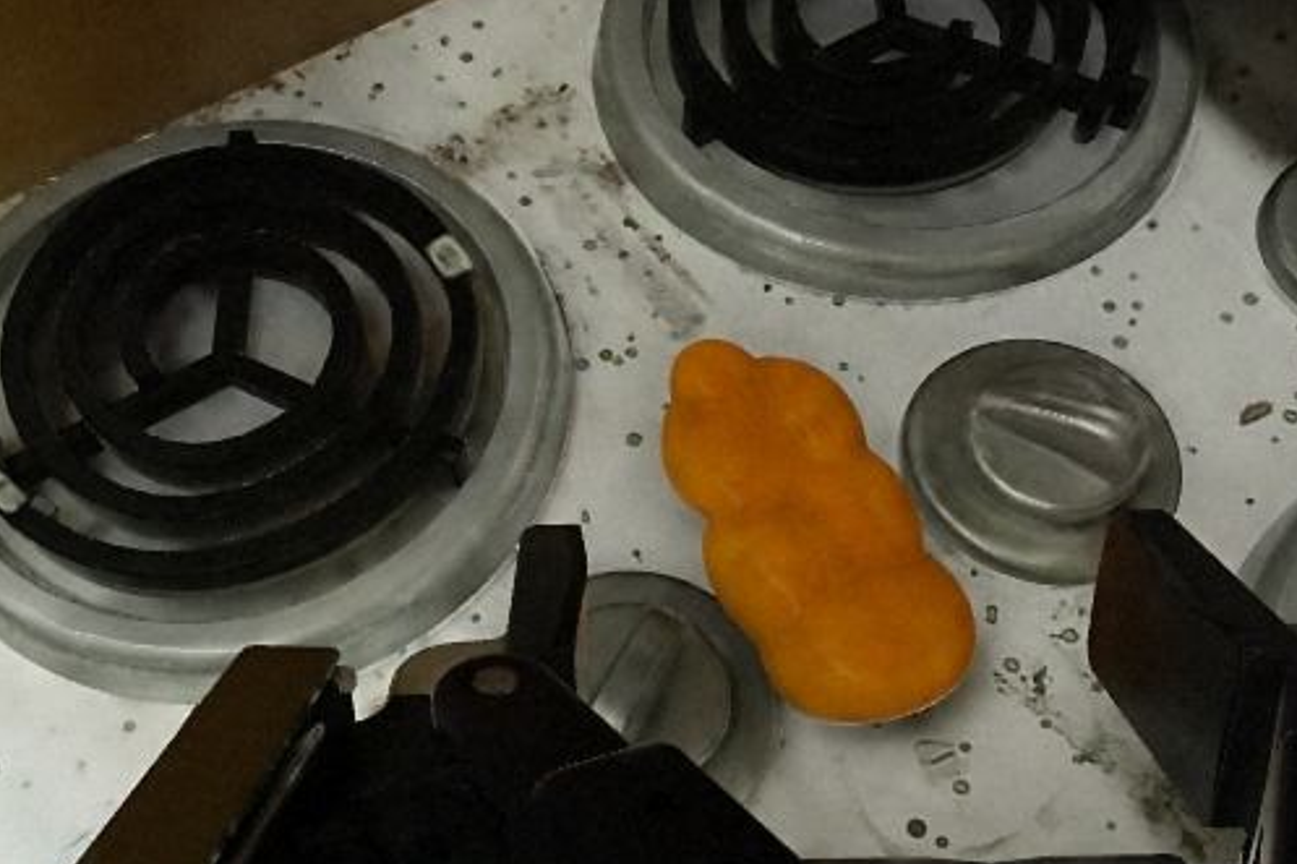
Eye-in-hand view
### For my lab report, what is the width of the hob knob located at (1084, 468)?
3.4cm

